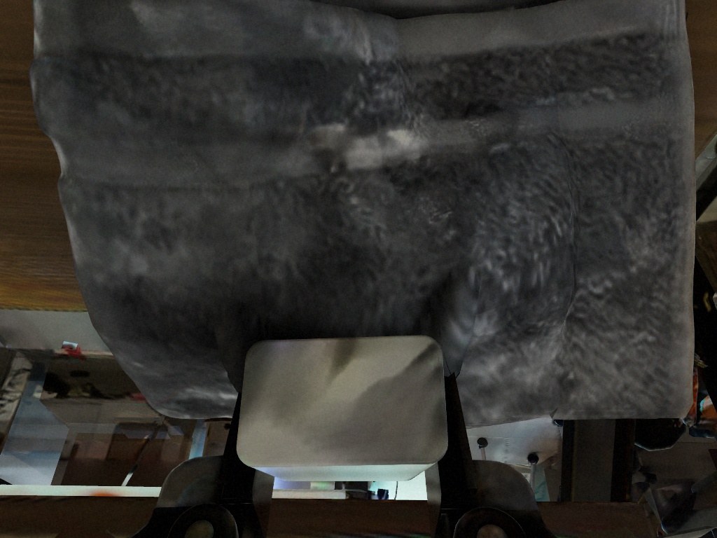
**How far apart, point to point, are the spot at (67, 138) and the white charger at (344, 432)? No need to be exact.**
3 in

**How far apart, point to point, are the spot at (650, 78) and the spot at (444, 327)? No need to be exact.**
3 in

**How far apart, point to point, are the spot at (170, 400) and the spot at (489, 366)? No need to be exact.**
4 in

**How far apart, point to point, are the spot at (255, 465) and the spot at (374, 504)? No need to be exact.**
6 in

